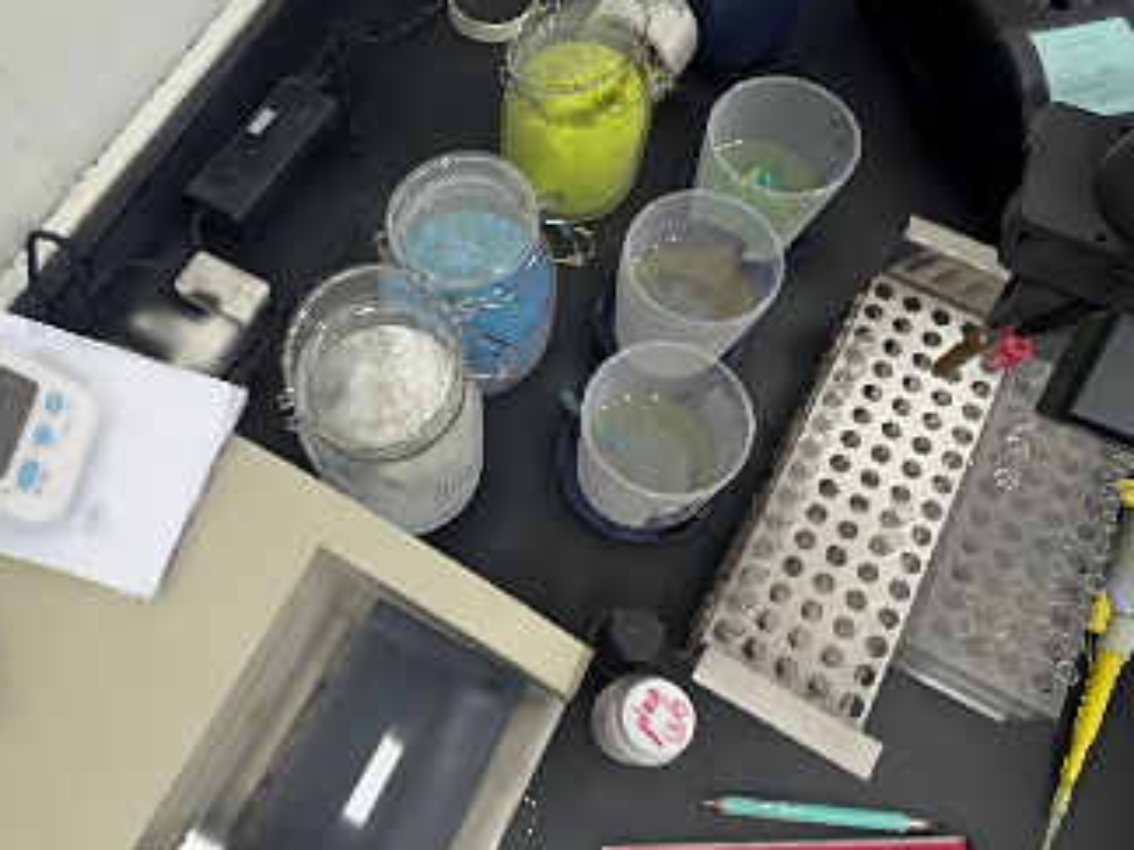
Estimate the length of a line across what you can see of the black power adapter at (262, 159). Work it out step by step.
Actual size ≈ 13.7 cm
Endpoints: (212, 219), (319, 91)
Size in the image = sqrt((319 - 212)^2 + (219 - 91)^2) = 167 px
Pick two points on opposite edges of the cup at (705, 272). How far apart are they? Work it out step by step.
Actual size ≈ 10.3 cm
Endpoints: (620, 266), (783, 278)
Size in the image = sqrt((783 - 620)^2 + (278 - 266)^2) = 163 px
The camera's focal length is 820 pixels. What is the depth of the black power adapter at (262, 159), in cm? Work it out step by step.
Distance = focal length * actual size / size in the image = 820 * 13.7 / 167 = 67.3 cm
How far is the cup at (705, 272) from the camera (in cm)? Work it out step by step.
Distance = focal length * actual size / size in the image = 820 * 10.3 / 163 = 51.8 cm
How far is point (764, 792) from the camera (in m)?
0.494
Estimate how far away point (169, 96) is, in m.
0.625
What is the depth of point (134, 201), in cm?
60.8
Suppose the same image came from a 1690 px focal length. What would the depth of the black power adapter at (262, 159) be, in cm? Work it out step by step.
Distance = focal length * actual size / size in the image = 1690 * 13.7 / 167 = 138.6 cm
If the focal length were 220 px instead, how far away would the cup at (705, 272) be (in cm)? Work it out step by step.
Distance = focal length * actual size / size in the image = 220 * 10.3 / 163 = 13.9 cm
